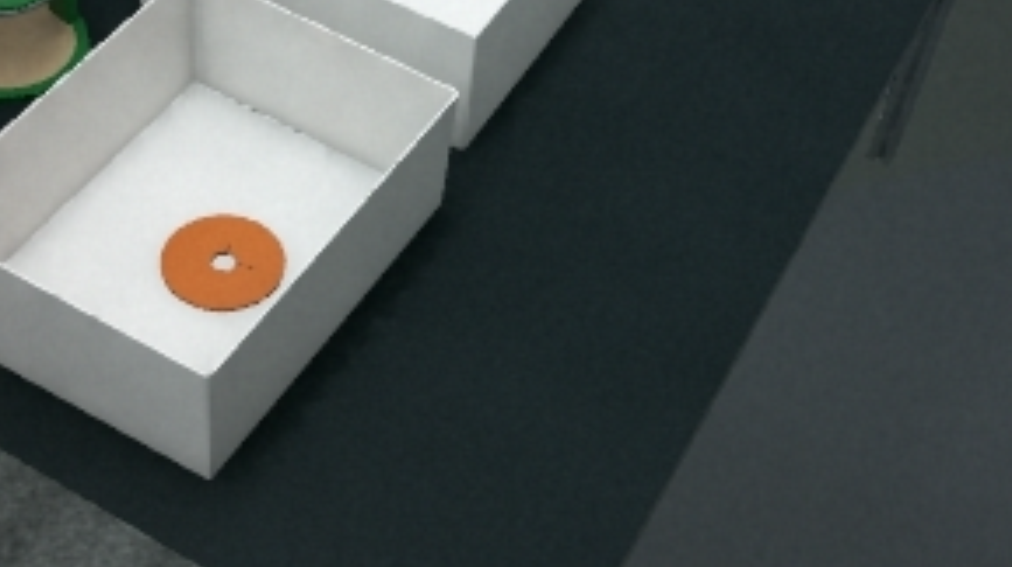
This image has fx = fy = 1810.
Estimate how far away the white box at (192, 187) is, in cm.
160.9
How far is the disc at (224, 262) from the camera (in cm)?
156.6
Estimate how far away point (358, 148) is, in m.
1.702
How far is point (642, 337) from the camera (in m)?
1.618
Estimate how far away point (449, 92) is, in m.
1.595
